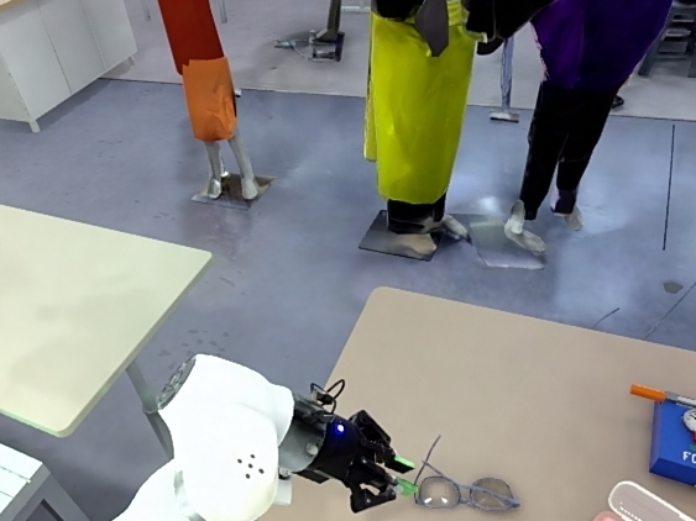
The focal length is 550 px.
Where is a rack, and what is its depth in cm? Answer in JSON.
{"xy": [668, 440], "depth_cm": 81.0}
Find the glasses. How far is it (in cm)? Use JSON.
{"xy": [502, 498], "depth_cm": 79.0}
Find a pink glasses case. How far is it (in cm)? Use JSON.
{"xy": [631, 495], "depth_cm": 76.2}
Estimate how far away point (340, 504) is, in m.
0.84
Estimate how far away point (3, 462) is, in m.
1.12
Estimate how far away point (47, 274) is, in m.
1.48
